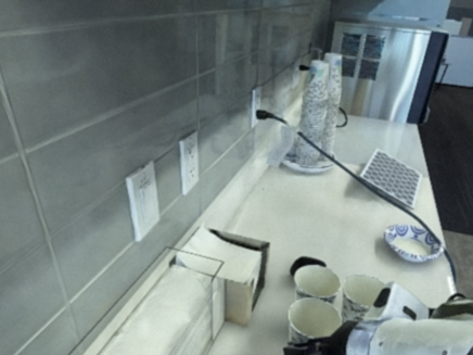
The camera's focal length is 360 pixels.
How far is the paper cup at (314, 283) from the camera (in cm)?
68.2
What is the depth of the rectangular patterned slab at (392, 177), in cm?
123.5
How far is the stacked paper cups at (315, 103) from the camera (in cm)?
124.6
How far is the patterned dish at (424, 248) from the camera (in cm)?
97.5
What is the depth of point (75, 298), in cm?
47.7
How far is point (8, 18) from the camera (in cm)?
31.5
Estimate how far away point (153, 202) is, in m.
0.605
